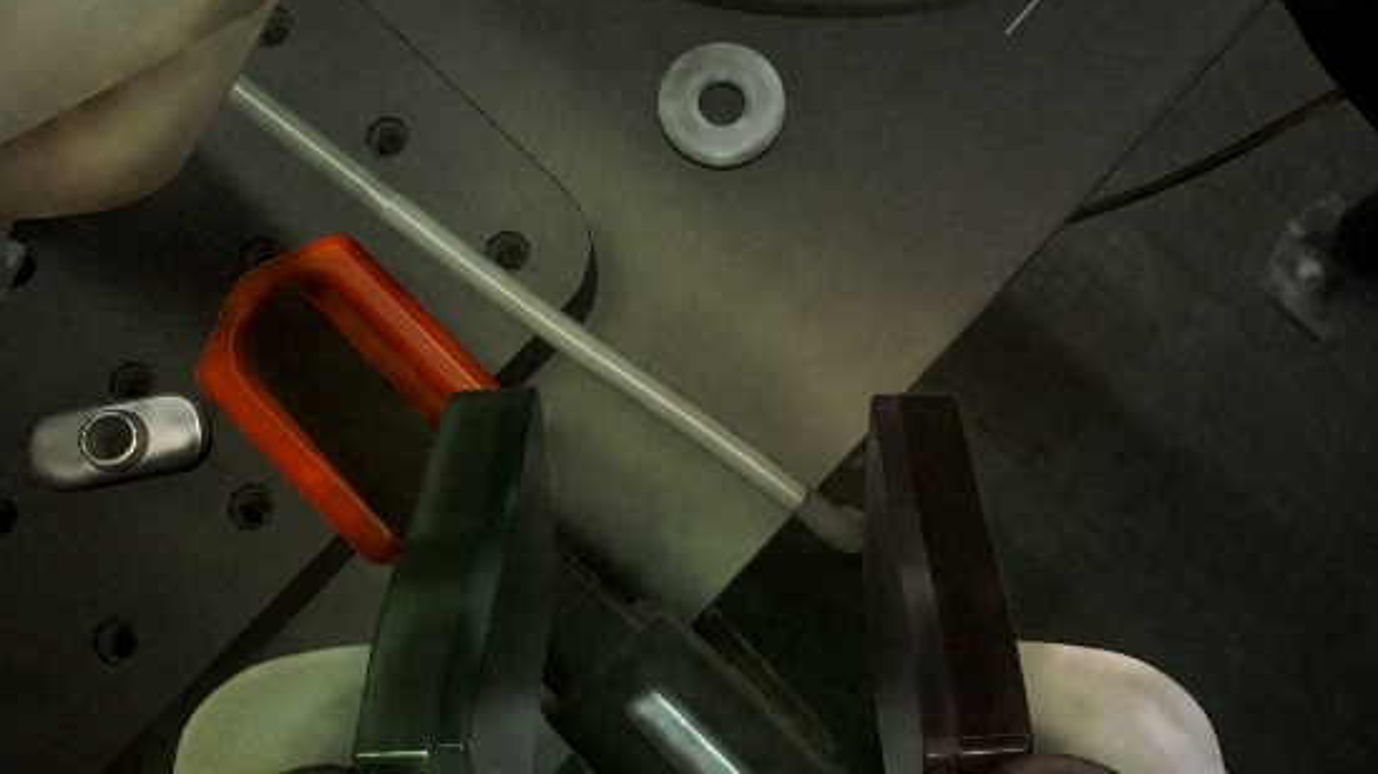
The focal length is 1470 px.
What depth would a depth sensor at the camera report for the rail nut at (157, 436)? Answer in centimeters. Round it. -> 21
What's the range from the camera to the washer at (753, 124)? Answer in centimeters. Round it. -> 23
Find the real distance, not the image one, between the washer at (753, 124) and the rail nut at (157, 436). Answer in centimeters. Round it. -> 10
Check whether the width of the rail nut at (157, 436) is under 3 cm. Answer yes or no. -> yes
